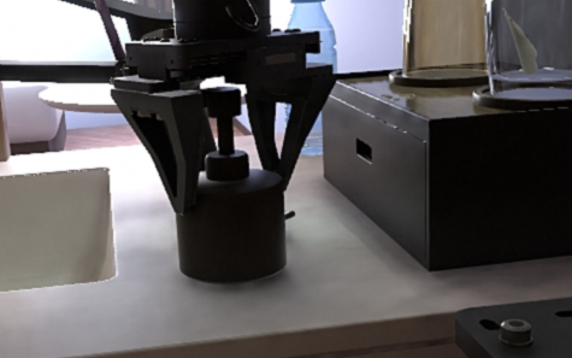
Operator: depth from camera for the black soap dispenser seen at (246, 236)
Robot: 0.49m
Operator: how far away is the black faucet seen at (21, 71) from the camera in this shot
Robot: 0.62m
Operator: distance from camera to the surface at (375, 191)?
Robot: 0.61m
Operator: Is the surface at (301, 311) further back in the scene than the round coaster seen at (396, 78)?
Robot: no
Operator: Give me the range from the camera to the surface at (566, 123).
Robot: 0.51m
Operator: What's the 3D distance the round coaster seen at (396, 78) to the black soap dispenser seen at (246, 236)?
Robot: 0.25m
